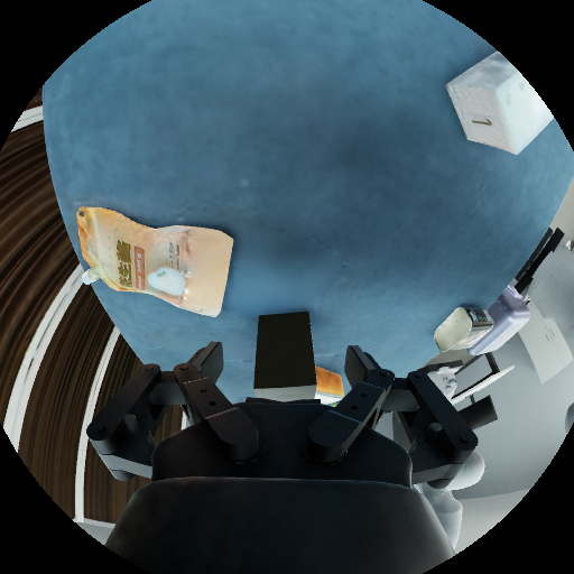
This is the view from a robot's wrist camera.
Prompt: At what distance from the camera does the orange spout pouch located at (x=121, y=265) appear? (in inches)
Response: 6.7 in

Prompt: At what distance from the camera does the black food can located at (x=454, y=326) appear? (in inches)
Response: 12.1 in

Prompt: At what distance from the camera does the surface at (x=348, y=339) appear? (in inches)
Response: 13.3 in

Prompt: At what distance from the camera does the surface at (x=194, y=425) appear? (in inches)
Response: 2.4 in

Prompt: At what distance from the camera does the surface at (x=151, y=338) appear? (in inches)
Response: 12.3 in

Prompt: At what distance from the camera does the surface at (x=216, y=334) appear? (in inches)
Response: 12.1 in

